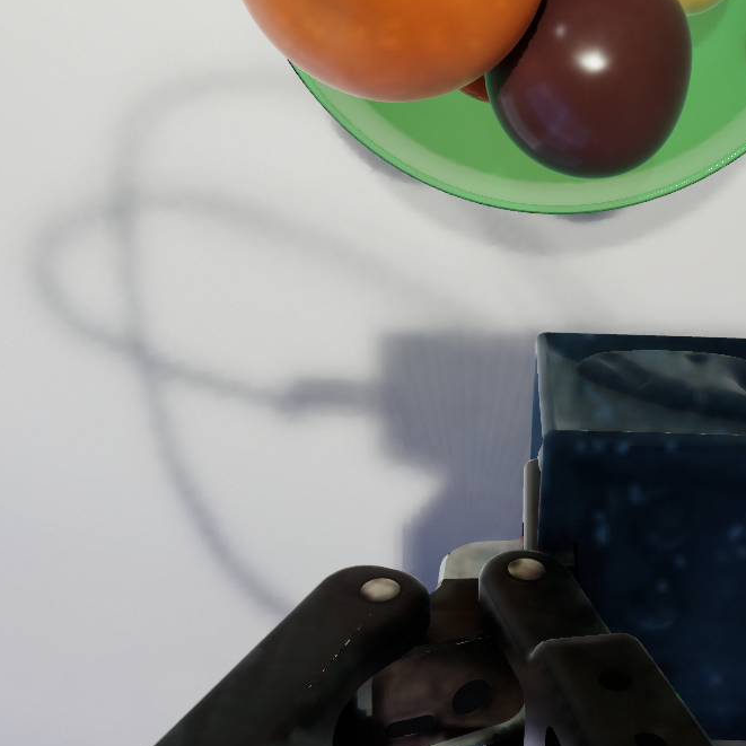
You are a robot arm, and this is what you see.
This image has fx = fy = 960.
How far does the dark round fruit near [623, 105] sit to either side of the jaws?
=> 0.2 inches left or so.
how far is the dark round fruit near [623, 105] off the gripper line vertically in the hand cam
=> Should be 2.7 inches up.
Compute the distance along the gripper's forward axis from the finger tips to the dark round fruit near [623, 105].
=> About 2.8 inches, forward only.
